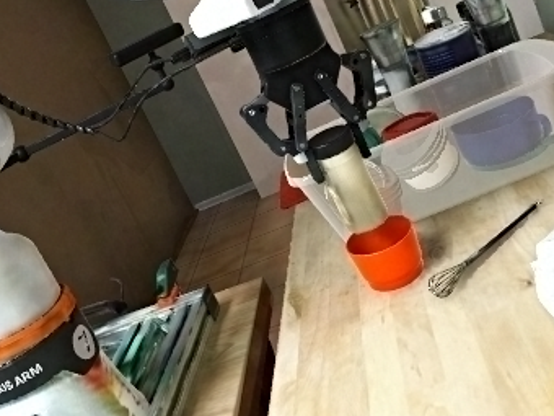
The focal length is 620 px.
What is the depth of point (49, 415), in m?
0.57
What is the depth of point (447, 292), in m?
0.60
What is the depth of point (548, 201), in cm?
66.6
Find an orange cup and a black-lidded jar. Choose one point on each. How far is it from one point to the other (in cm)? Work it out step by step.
Orange cup: at (385, 269), depth ≈ 62.8 cm
Black-lidded jar: at (356, 191), depth ≈ 62.0 cm
Difference across the image ≈ 8.5 cm
Depth difference = 62.8 − 62.0 = 0.8 cm
Straight-line distance = √(difference across the image² + depth difference²) = √(8.5² + 0.8²) = 8.5 cm
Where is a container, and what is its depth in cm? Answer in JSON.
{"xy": [520, 123], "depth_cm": 70.3}
